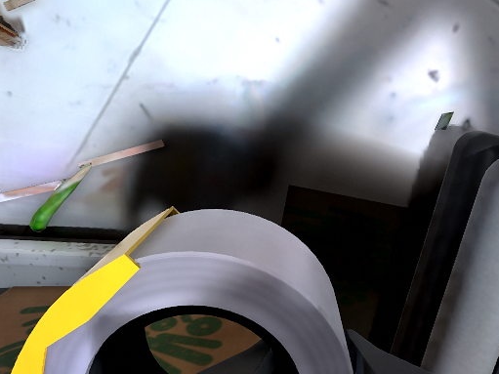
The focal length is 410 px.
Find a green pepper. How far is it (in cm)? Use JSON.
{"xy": [44, 218], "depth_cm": 51.5}
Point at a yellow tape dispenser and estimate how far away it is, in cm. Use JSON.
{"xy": [124, 299], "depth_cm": 12.8}
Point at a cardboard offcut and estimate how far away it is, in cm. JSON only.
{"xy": [21, 2], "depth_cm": 47.3}
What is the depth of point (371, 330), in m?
0.567
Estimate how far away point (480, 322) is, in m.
0.368
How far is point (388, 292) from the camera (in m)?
0.555
